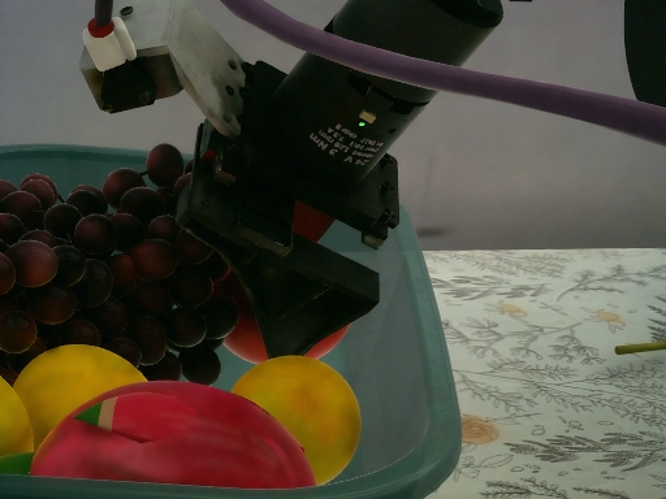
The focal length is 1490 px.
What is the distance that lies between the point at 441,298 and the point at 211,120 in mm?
274

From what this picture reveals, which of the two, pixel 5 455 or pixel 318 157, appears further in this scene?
pixel 318 157

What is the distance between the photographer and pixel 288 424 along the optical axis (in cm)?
61.3

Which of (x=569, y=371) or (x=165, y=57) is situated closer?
(x=165, y=57)

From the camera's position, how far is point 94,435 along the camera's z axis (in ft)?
1.708

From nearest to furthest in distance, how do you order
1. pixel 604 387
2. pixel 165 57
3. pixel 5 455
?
pixel 5 455, pixel 165 57, pixel 604 387

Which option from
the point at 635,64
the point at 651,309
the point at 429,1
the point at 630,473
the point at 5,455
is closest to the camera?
the point at 635,64

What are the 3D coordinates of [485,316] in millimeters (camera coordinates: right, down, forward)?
(89, 39, 865)

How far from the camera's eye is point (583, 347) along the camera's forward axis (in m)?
0.836

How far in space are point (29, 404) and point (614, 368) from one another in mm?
350

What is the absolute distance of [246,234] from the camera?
645mm

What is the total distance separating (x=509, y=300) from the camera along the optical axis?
2.922ft

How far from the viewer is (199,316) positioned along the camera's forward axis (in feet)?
2.264

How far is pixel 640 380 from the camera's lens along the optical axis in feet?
2.634

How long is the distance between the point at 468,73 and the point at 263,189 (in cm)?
38.4

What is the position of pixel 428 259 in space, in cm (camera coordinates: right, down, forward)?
(6.0, 0.6, 94.3)

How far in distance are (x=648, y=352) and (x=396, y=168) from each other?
0.691 feet

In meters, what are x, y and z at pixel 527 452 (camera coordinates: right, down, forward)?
(0.093, 0.097, 0.714)

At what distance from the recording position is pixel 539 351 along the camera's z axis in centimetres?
82.6

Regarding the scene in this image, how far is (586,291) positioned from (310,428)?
1.138 ft

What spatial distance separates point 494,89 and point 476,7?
0.344 m

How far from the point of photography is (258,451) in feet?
1.714

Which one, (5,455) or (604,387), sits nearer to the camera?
(5,455)
